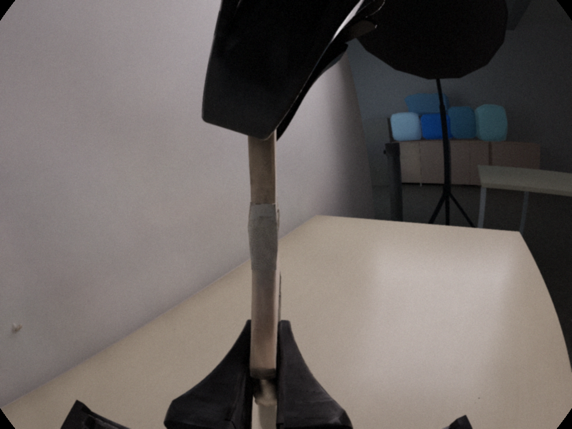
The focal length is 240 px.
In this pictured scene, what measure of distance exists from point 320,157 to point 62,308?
2.905 feet

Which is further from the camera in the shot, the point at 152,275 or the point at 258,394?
the point at 152,275

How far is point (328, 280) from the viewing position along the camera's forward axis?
468 mm

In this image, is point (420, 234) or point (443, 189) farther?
point (443, 189)

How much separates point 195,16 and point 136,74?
0.23 m

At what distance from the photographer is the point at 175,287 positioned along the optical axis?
1.462 feet

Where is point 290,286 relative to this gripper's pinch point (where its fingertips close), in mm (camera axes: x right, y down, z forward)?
(18, 81, 346)

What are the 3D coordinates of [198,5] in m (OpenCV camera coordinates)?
(-0.218, -0.518, 0.399)

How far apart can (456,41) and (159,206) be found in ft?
4.47

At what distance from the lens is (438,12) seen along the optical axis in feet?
2.17

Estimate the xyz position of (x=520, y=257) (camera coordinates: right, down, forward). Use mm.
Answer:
(530, 97, 345)

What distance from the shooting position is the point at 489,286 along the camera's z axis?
0.31 m

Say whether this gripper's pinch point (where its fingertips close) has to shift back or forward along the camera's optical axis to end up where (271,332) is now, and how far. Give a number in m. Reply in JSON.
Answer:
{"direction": "back", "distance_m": 0.031}

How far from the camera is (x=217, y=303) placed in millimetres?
444

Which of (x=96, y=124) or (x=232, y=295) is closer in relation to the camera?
(x=96, y=124)

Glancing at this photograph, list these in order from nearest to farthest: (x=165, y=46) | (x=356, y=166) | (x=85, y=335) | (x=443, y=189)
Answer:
(x=85, y=335) → (x=165, y=46) → (x=356, y=166) → (x=443, y=189)

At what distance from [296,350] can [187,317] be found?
15.53 inches

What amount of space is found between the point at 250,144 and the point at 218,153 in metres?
0.47

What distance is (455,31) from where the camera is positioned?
26.83 inches

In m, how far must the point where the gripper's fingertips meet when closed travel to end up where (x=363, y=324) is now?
0.27

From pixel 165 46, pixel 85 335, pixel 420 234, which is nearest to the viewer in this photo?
pixel 85 335

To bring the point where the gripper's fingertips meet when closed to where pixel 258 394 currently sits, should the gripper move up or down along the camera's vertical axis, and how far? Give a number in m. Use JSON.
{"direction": "down", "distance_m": 0.017}

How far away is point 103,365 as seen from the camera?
0.27m

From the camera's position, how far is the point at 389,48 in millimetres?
898

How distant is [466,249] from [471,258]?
0.149ft

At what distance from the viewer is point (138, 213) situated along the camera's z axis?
38.0 cm

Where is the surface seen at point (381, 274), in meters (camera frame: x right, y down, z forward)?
(0.193, 0.122, 0.447)
